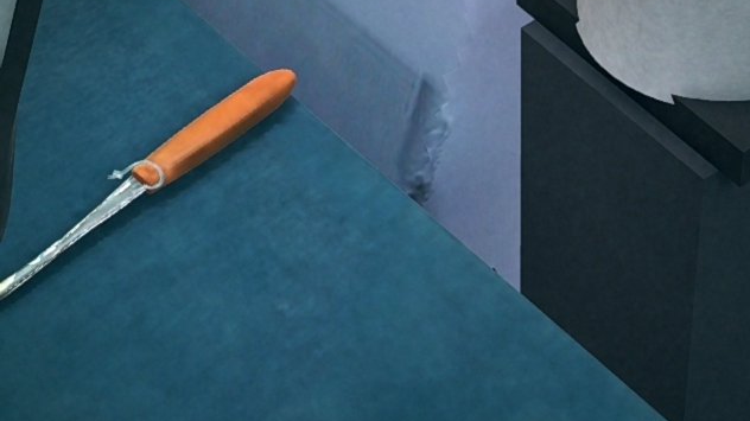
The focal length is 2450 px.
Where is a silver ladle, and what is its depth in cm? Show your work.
Pixel: (230, 126)
Opposite edges: (131, 165), (151, 194)
Size in the image = √((151 − 131)² + (194 − 165)²) = 35 px
True size ≈ 1.7 cm
Distance from the camera = focal length × true size ÷ size in the image = 2450 × 1.7 ÷ 35 = 119.0 cm
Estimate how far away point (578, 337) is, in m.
1.404
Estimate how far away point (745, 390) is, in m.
1.378
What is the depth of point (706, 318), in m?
1.293
